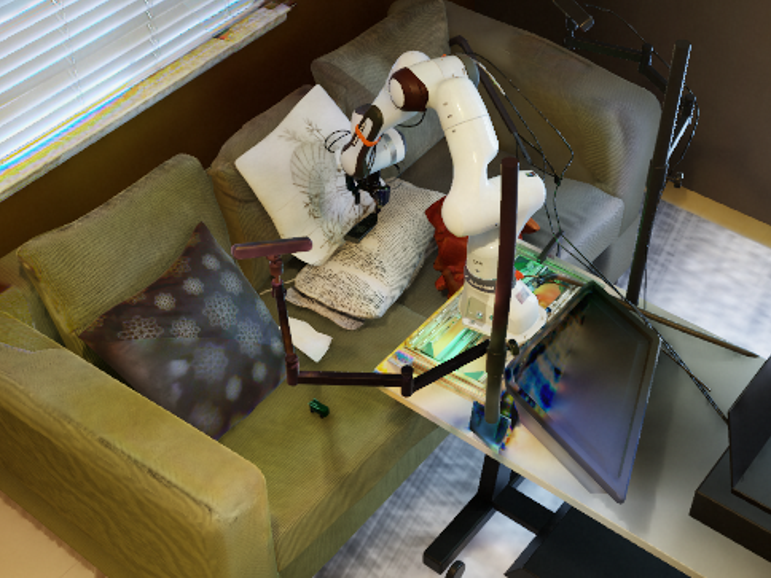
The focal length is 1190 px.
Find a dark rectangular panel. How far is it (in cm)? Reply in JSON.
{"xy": [596, 344], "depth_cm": 270.6}
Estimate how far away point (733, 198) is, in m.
4.499
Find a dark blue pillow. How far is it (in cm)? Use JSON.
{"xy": [206, 314], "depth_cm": 310.0}
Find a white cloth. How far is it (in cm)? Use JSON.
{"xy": [320, 343], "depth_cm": 336.3}
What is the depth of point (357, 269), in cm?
337.5
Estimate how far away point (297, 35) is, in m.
3.955
